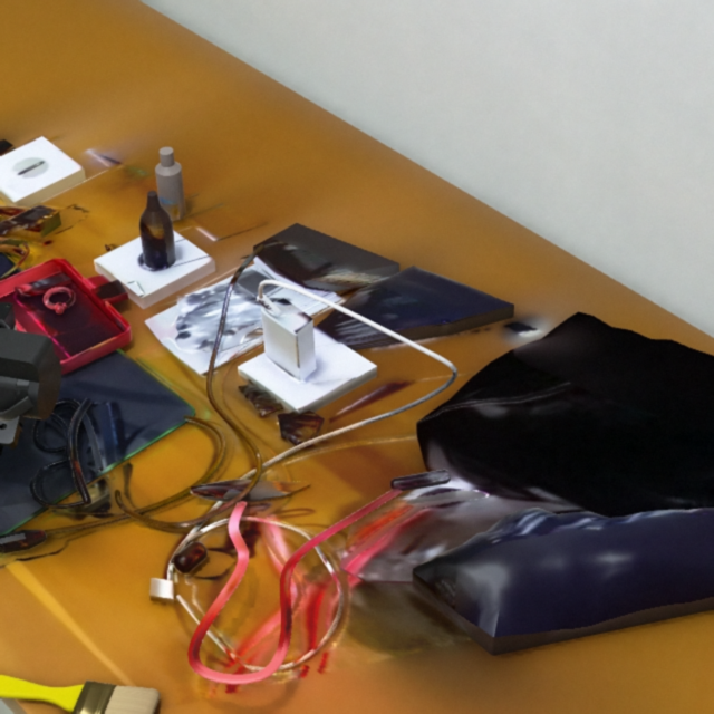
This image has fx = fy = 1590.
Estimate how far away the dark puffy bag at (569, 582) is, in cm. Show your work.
True span ≈ 11.5 cm
Endpoints: (555, 513), (581, 636)
Apparent span = √((581 - 555)² + (636 - 513)²) = 126 px
Distance from the camera = focal length × true span / apparent span = 1590 × 11.5 / 126 = 145.1 cm
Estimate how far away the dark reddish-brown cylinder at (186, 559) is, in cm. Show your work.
True span ≈ 3.3 cm
Endpoints: (176, 568), (204, 545)
Apparent span = √((204 - 176)² + (568 - 545)²) = 36 px
Distance from the camera = focal length × true span / apparent span = 1590 × 3.3 / 36 = 145.8 cm
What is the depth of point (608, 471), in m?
1.49
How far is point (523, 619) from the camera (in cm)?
137.3
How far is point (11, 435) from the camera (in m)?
1.44
